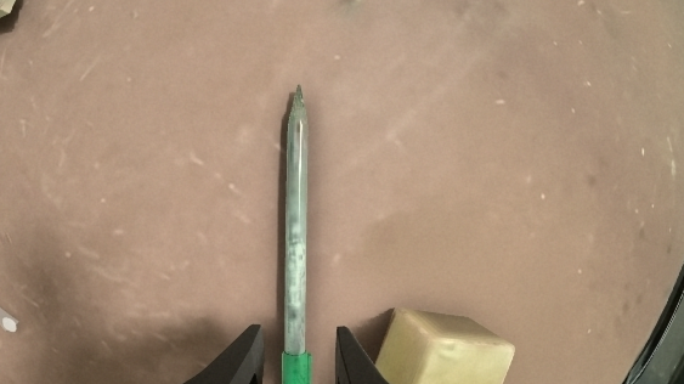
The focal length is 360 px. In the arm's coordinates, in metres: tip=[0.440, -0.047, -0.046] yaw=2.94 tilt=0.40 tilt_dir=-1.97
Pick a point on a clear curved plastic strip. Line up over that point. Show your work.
Clear curved plastic strip: at (1, 316)
Spot straight below the gripper: (297, 316)
Gap right in the image ~ -0.145 m
Gap up in the image ~ -0.018 m
Image right, in the arm's axes = (cos(yaw), sin(yaw)) = (cos(2.94), sin(2.94)) = (-0.980, 0.200)
Image up, in the arm's axes = (-sin(yaw), cos(yaw)) = (-0.200, -0.980)
Move = gap right * image right + gap up * image up = -0.145 * (-0.980, 0.200) + (-0.018) * (-0.200, -0.980) = (0.146, -0.011) m
Target = tip + move = (0.440, -0.047) + (0.146, -0.011) = (0.586, -0.058) m
Length of the move = sqrt(0.146**2 + (-0.011)**2) = 0.146 m
Lined up before moving (within 0.02 m)? 0.146 >= 0.02, so no
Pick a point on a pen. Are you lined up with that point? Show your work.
Pen: at (297, 125)
Spot straight below the gripper: (297, 316)
Gap right in the image ~ -0.001 m
Gap up in the image ~ 0.069 m
Image right, in the arm's axes = (cos(yaw), sin(yaw)) = (cos(2.94), sin(2.94)) = (-0.980, 0.200)
Image up, in the arm's axes = (-sin(yaw), cos(yaw)) = (-0.200, -0.980)
Move = gap right * image right + gap up * image up = -0.001 * (-0.980, 0.200) + 0.069 * (-0.200, -0.980) = (-0.013, -0.068) m
Target = tip + move = (0.440, -0.047) + (-0.013, -0.068) = (0.427, -0.115) m
Length of the move = sqrt((-0.013)**2 + (-0.068)**2) = 0.069 m
Lined up (within 0.02 m)? 0.069 >= 0.02, so no
